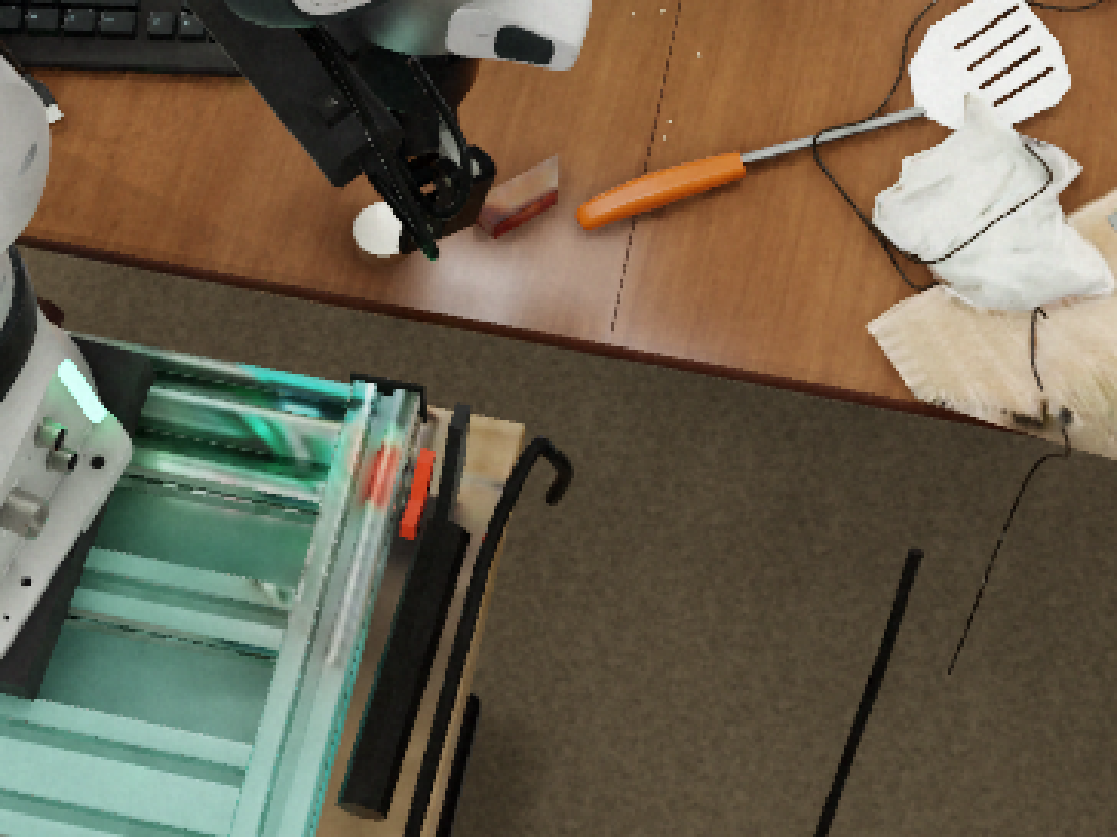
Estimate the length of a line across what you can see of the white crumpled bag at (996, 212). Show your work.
Actual size ≈ 13.0 cm
Edge pixels: (923, 150), (1092, 293)
Size in pixels = √((1092 − 923)² + (293 − 150)²) = 221 px
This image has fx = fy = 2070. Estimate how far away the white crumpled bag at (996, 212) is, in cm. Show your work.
Depth = focal length × actual size / size in pixels = 2070 × 13.0 / 221 = 121.8 cm
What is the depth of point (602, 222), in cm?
122.6
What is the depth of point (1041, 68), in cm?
125.9
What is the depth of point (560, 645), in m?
1.93
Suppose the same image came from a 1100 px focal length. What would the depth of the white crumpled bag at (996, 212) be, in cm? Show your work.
Depth = focal length × actual size / size in pixels = 1100 × 13.0 / 221 = 64.7 cm
